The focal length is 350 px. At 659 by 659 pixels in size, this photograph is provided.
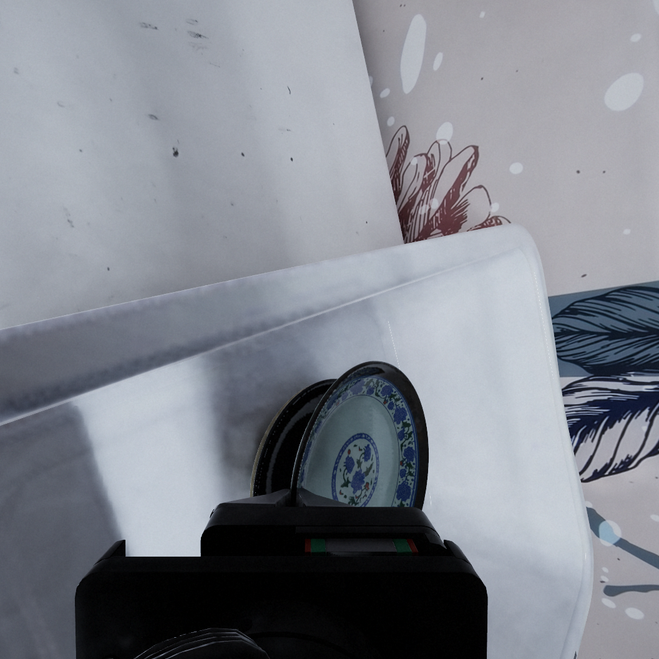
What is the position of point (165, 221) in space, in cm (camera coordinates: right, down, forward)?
(-10.9, -7.1, 22.7)

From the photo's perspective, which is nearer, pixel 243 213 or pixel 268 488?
pixel 268 488

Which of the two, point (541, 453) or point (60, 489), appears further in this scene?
point (541, 453)

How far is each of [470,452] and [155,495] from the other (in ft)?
0.939

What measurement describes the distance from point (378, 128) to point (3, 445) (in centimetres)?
43.2

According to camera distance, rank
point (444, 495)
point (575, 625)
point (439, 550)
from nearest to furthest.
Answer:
point (439, 550), point (575, 625), point (444, 495)

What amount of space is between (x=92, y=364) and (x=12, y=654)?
195mm

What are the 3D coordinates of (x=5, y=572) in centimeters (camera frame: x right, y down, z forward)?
(-15.4, 11.5, 15.2)

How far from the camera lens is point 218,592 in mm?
82

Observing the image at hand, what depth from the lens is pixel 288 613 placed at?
0.251 ft

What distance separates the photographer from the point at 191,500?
0.215 metres

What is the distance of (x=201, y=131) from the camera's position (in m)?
0.252

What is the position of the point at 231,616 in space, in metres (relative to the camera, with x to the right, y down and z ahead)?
(-0.023, 0.066, 0.077)

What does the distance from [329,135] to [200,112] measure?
0.137m

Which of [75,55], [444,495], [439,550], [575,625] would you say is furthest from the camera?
[444,495]

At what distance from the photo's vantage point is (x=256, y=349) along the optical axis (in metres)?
0.261

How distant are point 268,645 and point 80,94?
0.276 metres

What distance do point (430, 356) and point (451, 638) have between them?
0.279 m

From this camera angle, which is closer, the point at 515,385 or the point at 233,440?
the point at 233,440

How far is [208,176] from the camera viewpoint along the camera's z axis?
0.252m

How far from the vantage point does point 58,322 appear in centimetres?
6.7

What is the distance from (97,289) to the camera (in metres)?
0.195

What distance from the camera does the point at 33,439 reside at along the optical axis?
16.4cm
